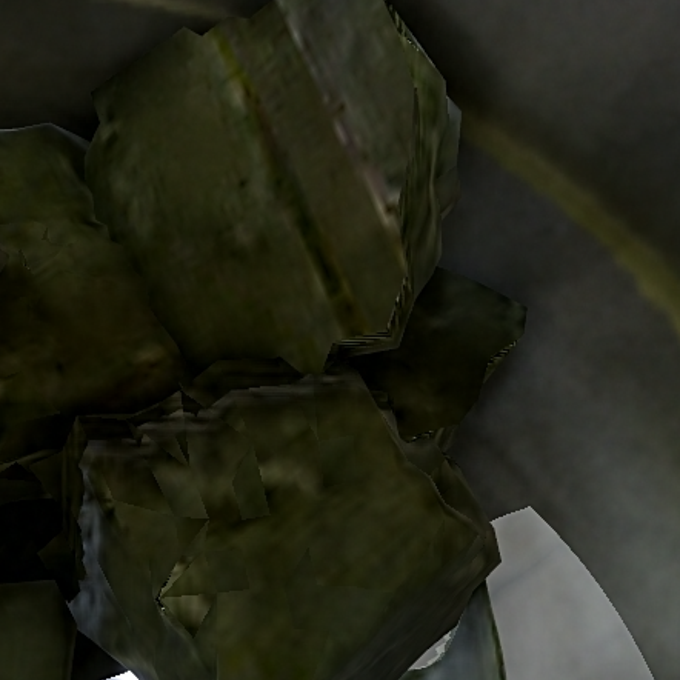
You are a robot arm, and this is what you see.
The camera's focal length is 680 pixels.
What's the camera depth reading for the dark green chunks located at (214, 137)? 8.9 cm.
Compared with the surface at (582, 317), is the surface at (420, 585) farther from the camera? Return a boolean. False
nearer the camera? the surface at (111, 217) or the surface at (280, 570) The surface at (280, 570).
